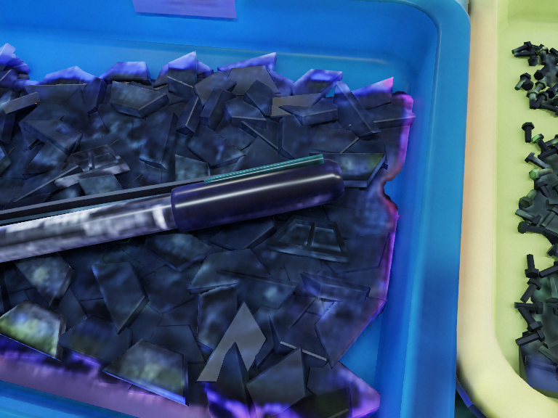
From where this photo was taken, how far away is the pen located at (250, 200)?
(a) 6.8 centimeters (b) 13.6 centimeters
b
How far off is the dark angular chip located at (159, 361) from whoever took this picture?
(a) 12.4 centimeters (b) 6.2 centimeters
a
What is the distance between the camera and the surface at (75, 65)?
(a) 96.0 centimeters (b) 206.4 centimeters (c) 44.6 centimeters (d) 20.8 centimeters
d
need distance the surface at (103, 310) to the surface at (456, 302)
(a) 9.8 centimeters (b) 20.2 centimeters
a
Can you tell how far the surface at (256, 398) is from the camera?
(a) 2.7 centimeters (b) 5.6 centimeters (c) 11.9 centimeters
c
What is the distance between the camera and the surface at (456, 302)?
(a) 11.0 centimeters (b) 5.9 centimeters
a
